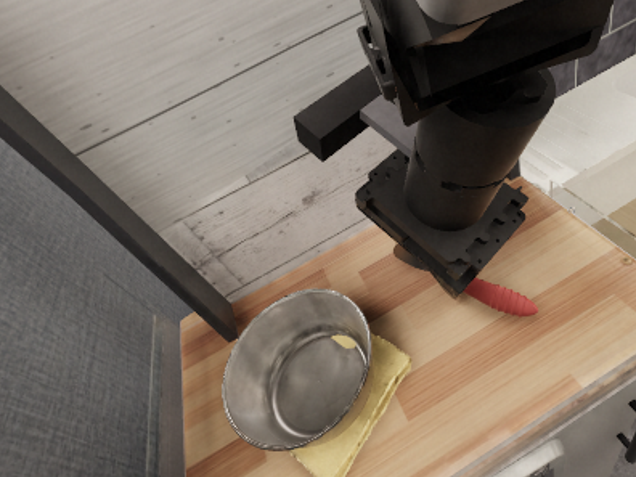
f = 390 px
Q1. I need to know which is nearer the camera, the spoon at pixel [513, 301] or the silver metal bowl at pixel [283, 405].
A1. The spoon.

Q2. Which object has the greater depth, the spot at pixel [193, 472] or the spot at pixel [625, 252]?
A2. The spot at pixel [193, 472].

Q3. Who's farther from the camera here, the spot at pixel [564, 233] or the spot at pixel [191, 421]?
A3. The spot at pixel [191, 421].

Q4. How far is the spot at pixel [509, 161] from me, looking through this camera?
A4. 0.173 m.

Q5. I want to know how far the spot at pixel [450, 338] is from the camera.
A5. 0.314 m.

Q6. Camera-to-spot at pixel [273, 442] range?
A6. 0.294 m.

